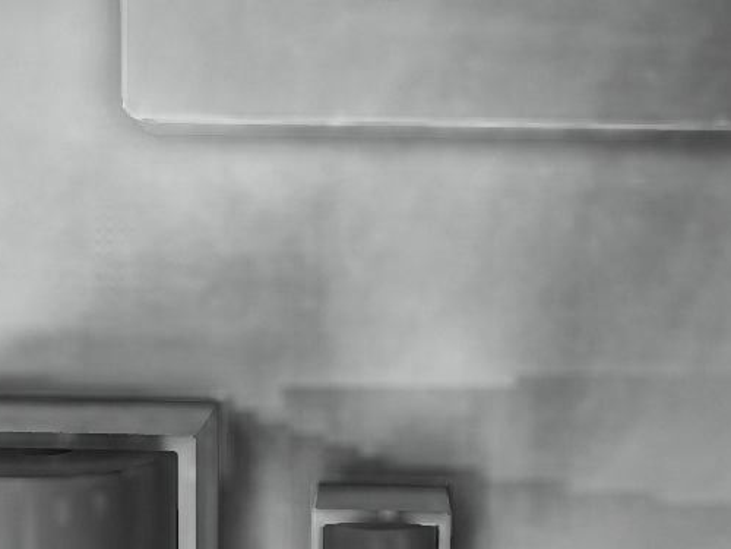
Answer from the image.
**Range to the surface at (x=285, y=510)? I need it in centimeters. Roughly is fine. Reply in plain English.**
In camera coordinates, the surface at (x=285, y=510) has a depth of 18 cm.

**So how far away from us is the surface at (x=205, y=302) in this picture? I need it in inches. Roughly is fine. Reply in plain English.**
From where the picture was taken, the surface at (x=205, y=302) is about 7 in away.

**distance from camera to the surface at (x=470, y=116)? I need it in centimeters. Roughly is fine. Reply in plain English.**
The surface at (x=470, y=116) is at a depth of 16 cm.

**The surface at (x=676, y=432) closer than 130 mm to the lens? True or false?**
false

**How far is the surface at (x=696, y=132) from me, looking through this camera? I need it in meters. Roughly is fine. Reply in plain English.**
The estimated depth of the surface at (x=696, y=132) from the camera is 0.17 m.

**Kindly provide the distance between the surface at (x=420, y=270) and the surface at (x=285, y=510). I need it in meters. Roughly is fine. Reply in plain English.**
The segment joining the surface at (x=420, y=270) and the surface at (x=285, y=510) has a length of 0.04 m.

